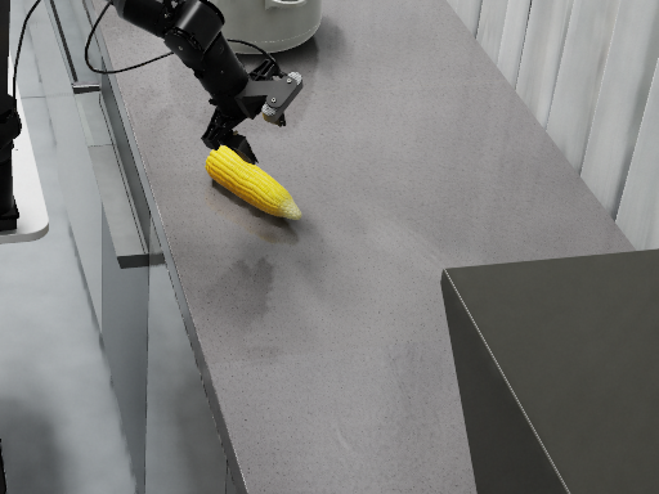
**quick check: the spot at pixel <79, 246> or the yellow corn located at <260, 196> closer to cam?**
yellow corn located at <260, 196>

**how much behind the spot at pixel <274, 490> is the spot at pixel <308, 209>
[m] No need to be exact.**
0.5

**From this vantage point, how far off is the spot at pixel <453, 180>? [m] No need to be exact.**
2.2

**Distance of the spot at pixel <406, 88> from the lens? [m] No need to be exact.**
2.4

